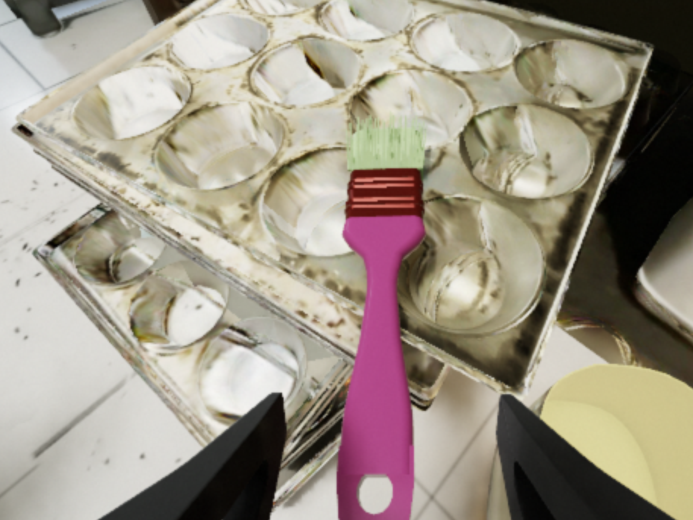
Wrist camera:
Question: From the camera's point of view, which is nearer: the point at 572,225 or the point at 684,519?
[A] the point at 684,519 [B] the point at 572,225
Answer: B

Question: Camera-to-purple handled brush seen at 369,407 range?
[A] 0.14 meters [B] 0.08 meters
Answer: A

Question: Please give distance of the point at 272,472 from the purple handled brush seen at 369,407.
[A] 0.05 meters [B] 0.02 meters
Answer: A

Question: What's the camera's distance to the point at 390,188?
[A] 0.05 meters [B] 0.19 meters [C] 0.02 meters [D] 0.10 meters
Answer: B

